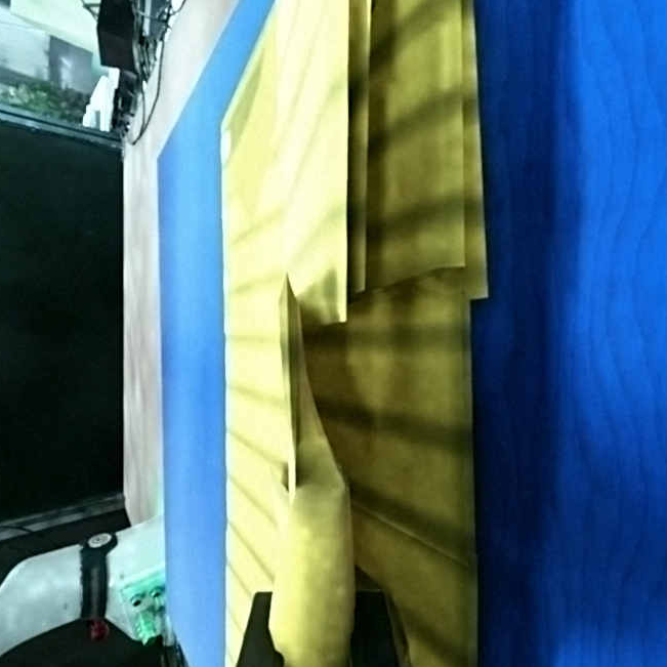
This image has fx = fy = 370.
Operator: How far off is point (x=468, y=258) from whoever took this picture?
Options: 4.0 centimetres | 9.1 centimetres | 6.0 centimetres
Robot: 9.1 centimetres
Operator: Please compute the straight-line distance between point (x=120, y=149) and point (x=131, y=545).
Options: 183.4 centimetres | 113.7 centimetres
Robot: 113.7 centimetres
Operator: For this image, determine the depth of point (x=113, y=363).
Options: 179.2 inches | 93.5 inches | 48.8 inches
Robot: 48.8 inches
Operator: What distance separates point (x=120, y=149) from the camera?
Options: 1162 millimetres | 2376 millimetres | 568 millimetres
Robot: 1162 millimetres
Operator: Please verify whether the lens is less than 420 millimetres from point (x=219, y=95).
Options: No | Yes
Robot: Yes
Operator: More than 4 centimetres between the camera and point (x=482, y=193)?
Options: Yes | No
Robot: Yes
